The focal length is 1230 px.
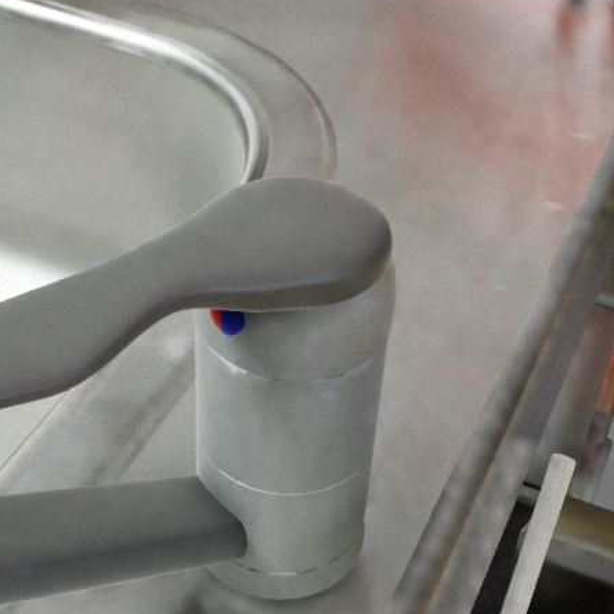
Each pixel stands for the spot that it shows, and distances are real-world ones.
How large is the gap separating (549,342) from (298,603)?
0.297 ft

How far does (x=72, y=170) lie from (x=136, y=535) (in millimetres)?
328

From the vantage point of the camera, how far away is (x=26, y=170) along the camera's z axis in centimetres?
57.8

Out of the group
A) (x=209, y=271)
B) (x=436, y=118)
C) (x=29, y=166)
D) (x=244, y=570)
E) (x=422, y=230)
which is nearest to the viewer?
(x=209, y=271)

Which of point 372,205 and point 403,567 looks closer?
point 372,205

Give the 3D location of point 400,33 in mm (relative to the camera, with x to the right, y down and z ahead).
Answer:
(41, -119, 534)

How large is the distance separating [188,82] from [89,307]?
305 mm

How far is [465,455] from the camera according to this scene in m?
0.26

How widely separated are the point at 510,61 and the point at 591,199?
0.20 metres

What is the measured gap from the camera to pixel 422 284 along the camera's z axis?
1.333 ft

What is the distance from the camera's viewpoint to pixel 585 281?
35.7cm

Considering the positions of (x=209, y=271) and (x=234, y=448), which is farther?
(x=234, y=448)

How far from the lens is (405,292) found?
0.40m

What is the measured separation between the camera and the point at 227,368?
26.5 cm

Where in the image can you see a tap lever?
[300, 217]

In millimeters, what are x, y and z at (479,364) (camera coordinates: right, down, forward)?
(53, 18, 379)

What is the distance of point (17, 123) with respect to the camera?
56.3 centimetres

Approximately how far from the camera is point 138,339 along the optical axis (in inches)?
14.68
